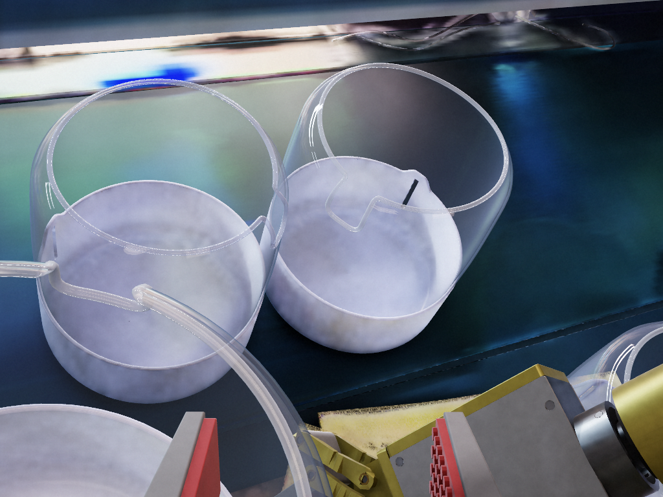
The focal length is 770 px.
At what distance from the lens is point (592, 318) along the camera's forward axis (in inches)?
30.43

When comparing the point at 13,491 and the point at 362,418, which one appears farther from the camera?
the point at 362,418

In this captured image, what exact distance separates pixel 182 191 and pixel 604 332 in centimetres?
43.7

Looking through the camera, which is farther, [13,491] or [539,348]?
[539,348]

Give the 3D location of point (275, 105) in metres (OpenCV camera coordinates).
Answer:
(-0.061, -0.157, 0.839)

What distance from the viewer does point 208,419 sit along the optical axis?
18.5cm

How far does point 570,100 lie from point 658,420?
2.403 ft

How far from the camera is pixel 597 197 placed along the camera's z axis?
2.885ft

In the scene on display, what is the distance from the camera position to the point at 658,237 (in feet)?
2.839

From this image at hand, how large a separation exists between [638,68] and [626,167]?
0.209 meters

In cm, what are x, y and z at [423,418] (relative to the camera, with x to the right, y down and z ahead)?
(7.8, 14.4, 64.8)

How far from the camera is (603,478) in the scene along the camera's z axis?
319mm

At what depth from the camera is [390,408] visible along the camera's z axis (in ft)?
2.108

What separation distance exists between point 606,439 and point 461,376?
37.8 centimetres

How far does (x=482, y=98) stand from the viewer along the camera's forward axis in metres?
0.932

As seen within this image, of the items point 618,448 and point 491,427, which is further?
point 491,427

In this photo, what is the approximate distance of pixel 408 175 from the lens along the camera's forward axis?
0.719m
